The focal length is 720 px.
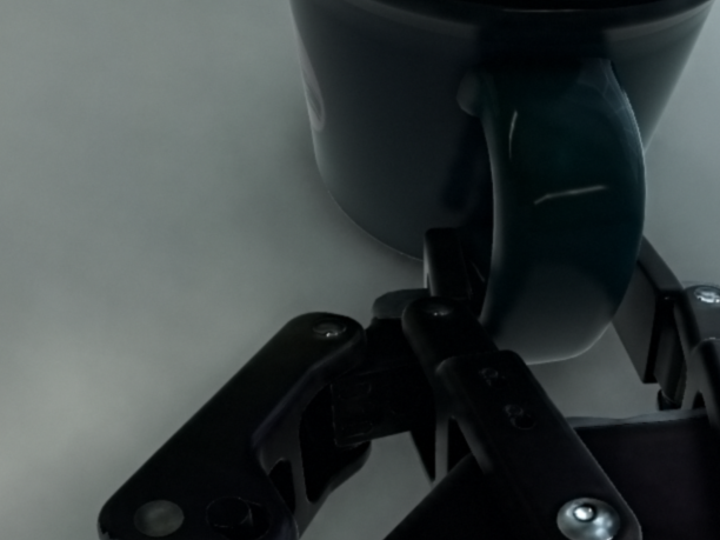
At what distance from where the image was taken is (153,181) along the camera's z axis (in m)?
0.21

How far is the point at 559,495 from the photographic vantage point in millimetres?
72

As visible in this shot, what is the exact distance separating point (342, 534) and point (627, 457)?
0.09 m

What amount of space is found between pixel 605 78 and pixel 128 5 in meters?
0.21

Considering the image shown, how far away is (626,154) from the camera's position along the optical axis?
10.6cm

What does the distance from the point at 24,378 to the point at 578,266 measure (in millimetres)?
146

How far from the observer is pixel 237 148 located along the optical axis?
214mm

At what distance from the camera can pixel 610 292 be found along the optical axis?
118mm

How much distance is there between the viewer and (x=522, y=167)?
4.19 inches

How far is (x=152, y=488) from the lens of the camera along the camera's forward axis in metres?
0.08

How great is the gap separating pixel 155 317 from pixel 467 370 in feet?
0.37

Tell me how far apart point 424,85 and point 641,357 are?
70 millimetres

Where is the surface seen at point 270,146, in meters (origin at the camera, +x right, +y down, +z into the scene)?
(-0.027, -0.037, 0.213)

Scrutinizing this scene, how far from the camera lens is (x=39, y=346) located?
0.18 m

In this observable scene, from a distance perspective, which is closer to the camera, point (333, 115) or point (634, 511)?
point (634, 511)

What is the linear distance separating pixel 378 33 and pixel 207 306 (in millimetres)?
94

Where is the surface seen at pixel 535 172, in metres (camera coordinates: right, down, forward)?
(0.027, -0.015, 0.106)

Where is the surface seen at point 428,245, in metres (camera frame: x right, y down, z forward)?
(0.015, -0.005, 0.153)

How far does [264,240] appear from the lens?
19.6 cm
